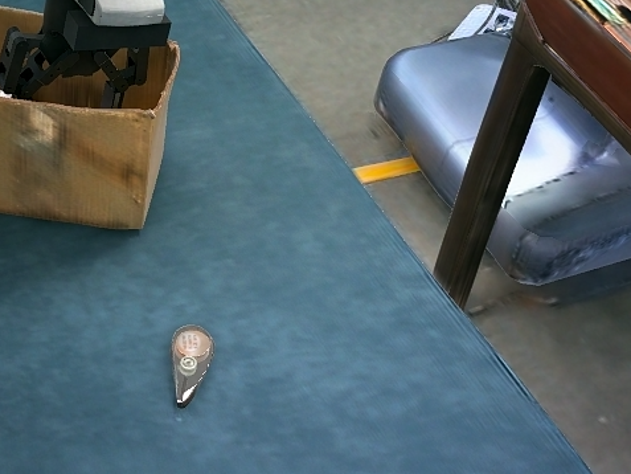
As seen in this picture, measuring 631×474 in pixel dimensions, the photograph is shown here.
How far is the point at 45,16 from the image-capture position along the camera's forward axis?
109.9 centimetres

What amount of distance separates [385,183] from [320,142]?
1126 millimetres

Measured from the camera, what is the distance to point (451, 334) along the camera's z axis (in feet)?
3.90

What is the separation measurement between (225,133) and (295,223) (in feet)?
0.51

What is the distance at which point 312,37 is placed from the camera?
2806 mm

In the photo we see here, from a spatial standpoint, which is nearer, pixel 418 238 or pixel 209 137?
pixel 209 137

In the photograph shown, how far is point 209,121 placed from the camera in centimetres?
136.1

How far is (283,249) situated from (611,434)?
42.75 inches

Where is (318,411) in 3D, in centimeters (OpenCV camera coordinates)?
(0.2, 16.0, 109.6)

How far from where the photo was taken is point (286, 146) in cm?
135.1

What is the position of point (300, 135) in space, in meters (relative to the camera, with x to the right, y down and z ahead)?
(-0.017, -0.116, 1.368)

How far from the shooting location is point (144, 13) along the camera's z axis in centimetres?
103.8

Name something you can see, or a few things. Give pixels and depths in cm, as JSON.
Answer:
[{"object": "teardrop shaped correction tape", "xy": [191, 355], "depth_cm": 110.2}]

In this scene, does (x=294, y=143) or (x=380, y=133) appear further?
(x=380, y=133)

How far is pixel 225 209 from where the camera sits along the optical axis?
126.3 centimetres

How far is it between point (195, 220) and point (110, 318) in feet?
0.53

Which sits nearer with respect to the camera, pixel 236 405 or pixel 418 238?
pixel 236 405

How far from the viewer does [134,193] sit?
118.1 centimetres
